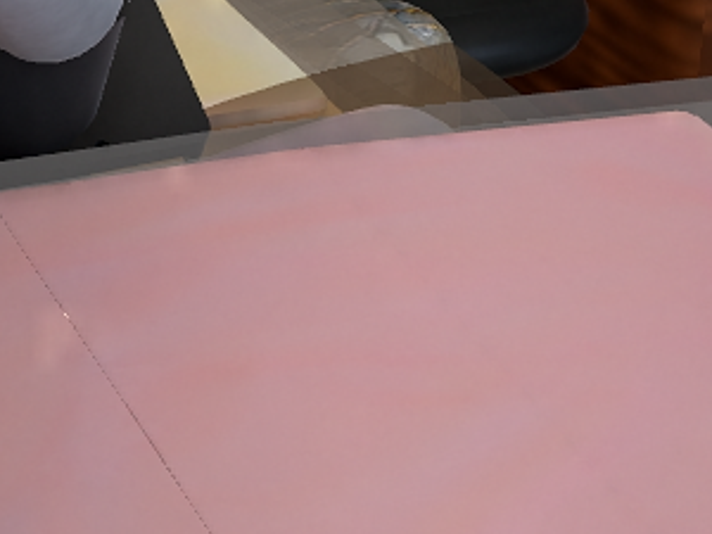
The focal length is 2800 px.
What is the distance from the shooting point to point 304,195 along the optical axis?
2.139 feet

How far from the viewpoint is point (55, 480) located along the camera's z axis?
1.781ft

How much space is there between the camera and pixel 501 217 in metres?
0.65

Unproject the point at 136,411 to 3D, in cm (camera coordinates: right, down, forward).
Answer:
(-4.4, 2.9, 56.5)

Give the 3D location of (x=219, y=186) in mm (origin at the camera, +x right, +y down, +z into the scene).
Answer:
(-32, -19, 654)

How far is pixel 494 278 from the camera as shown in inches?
24.51

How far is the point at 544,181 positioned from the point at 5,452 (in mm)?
174

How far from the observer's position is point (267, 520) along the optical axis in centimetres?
53.3

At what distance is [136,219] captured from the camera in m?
0.64

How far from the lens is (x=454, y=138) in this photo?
68.6 centimetres

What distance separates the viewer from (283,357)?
587mm

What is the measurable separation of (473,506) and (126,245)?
0.408ft

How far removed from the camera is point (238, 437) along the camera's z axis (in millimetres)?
558

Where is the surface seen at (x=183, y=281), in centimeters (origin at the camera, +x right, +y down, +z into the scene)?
(-3.8, 0.3, 61.3)
